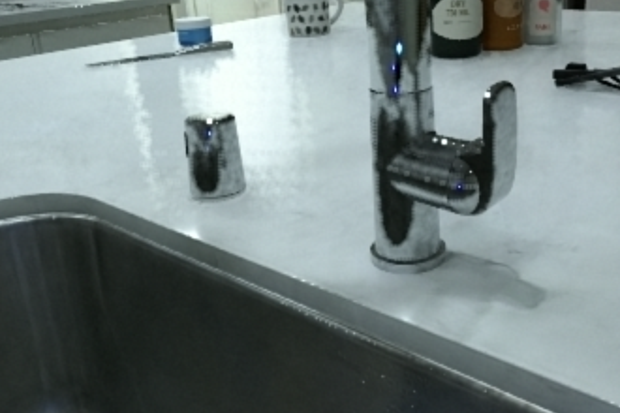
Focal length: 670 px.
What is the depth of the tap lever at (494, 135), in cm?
37.6
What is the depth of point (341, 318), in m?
0.40
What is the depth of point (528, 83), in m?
0.90
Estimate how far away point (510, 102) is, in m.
0.36
